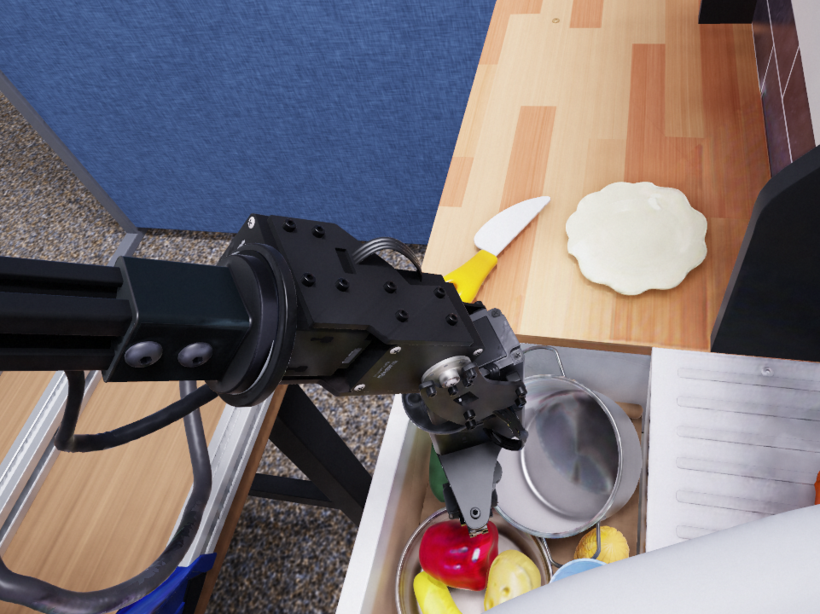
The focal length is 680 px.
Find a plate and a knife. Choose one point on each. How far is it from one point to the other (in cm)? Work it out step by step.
Plate: pixel (613, 240), depth ≈ 47.2 cm
Knife: pixel (500, 225), depth ≈ 49.2 cm
Gap in the image plane ≈ 7.8 cm
Depth gap = 49.2 - 47.2 = 2.0 cm
Total distance = √(gap in the image plane² + depth gap²) = √(7.8² + 2.0²) = 8.1 cm
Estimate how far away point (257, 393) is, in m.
0.192
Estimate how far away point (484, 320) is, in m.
0.291
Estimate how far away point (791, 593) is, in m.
0.119
